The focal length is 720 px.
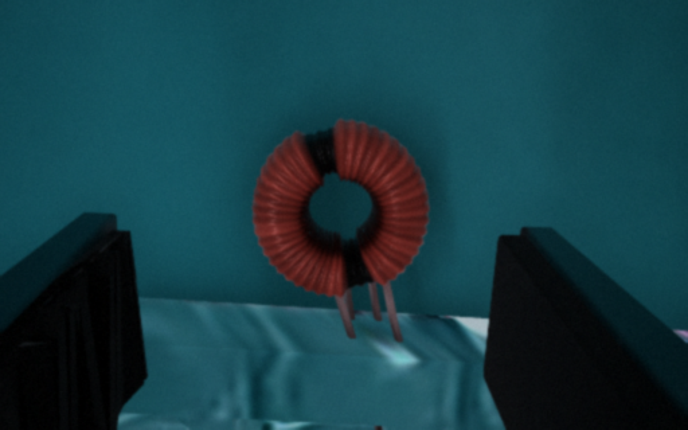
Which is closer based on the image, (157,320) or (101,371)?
(101,371)

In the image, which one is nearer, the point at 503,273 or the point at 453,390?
the point at 503,273

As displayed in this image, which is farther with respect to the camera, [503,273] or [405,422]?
[405,422]

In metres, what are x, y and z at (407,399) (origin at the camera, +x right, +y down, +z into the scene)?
(0.010, 0.029, 0.114)

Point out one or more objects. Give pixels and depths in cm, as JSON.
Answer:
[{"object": "copper coil", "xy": [276, 211], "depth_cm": 10.6}]

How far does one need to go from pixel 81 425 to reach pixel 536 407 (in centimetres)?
4.3

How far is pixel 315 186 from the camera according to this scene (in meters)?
0.106

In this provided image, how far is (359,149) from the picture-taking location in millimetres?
104

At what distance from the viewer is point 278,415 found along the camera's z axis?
0.114 meters

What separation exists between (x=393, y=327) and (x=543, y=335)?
5.0cm

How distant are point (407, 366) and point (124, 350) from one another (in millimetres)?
48

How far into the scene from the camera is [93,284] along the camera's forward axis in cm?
6.8

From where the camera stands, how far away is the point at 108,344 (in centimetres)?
7.0

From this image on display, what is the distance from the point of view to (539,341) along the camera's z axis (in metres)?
0.068

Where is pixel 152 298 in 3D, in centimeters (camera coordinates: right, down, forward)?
(-3.3, 1.4, 12.2)

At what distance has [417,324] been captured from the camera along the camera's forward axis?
12.2 centimetres

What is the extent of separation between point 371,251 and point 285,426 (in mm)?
39

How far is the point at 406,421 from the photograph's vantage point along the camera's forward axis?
11.5 cm
